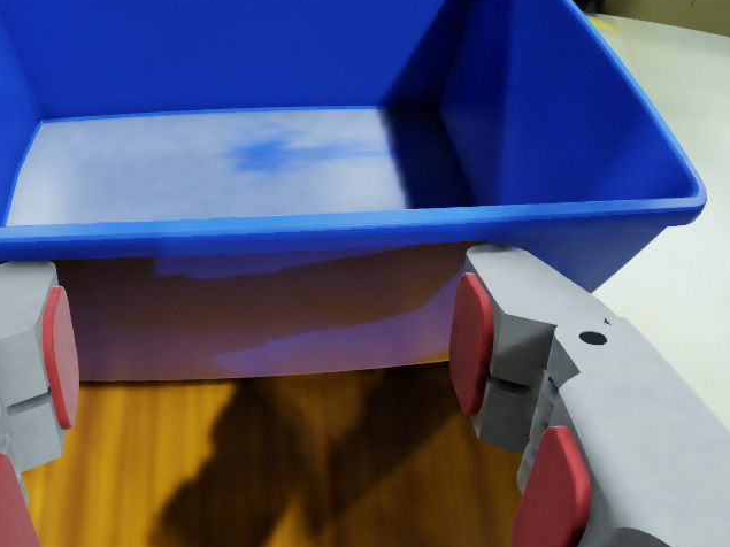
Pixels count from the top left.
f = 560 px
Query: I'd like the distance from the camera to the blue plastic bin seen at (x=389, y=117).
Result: about 14.5 in
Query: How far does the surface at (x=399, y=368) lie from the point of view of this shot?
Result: about 11.3 in
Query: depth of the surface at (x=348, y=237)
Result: about 5.6 in
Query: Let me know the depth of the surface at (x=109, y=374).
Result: about 9.1 in
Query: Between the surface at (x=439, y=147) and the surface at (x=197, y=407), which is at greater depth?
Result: the surface at (x=439, y=147)
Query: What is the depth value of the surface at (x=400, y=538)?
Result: about 9.4 in
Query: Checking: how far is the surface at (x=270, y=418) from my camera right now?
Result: about 10.3 in
